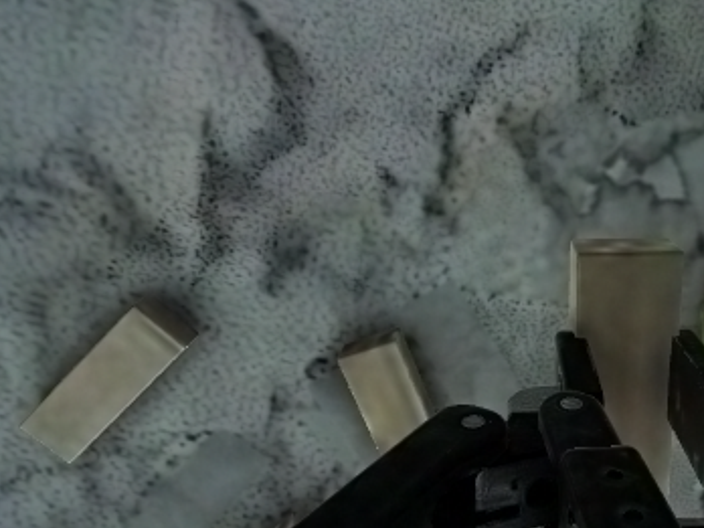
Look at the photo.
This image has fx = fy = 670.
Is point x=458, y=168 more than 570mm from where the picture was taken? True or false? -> False.
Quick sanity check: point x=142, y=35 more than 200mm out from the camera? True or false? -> True.
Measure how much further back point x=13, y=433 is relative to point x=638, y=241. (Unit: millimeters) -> 176mm.
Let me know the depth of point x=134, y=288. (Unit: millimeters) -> 297mm.
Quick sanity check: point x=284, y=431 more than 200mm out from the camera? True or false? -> True.
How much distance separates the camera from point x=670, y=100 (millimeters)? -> 233mm.
